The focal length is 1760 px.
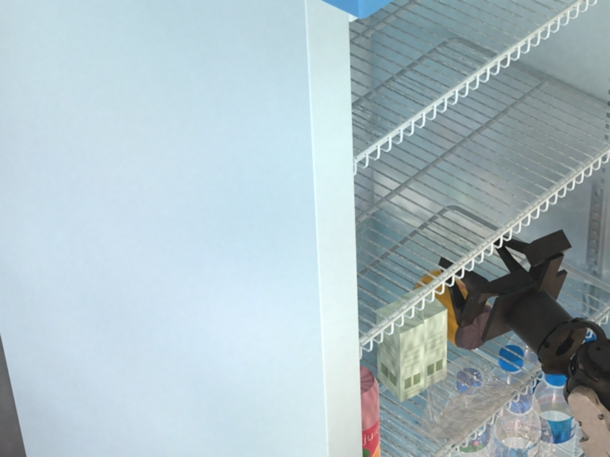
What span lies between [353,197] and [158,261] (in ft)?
0.88

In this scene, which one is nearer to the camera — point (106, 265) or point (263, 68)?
point (263, 68)

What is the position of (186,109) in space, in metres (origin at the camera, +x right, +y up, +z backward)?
(-0.099, 0.099, -1.473)

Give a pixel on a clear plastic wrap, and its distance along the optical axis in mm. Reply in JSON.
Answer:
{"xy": [453, 403], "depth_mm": 1920}

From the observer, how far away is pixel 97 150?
1615mm

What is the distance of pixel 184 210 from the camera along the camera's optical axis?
5.115 feet

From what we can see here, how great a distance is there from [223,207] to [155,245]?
14.2cm

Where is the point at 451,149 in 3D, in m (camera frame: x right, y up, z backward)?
(0.157, 0.085, -1.889)

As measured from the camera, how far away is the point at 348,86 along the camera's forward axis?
1.37 m

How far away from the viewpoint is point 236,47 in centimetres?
137.6

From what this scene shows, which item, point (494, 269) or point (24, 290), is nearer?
point (24, 290)

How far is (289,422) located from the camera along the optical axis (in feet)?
5.31

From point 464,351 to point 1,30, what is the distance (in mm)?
965

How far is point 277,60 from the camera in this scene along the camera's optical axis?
4.418 ft

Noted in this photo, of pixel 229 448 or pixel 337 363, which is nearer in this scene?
pixel 337 363

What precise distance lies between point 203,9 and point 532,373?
0.77 m

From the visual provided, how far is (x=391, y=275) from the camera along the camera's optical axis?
7.900ft

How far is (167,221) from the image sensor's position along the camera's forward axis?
159.0 cm
